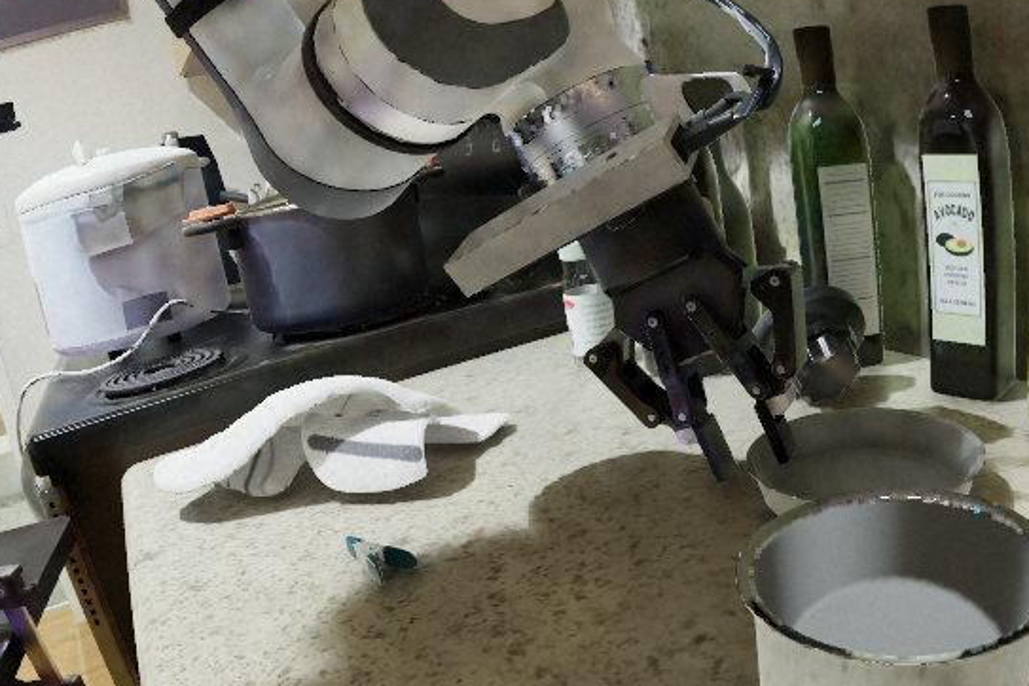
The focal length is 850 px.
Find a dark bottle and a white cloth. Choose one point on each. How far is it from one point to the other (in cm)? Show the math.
Dark bottle: at (967, 143), depth: about 46.5 cm
White cloth: at (387, 451), depth: about 55.5 cm
Gap across the image: about 42.5 cm
Depth gap = 55.5 - 46.5 = 9.0 cm
Distance = sqrt(gap across the image^2 + depth gap^2) = sqrt(42.5^2 + 9.0^2) = 43.4 cm
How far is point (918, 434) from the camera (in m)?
0.46
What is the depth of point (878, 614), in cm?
28.5
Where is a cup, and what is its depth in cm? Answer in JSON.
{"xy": [882, 611], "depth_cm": 28.4}
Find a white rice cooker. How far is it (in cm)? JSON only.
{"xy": [101, 270], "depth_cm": 95.4}
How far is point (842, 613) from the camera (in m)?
0.29
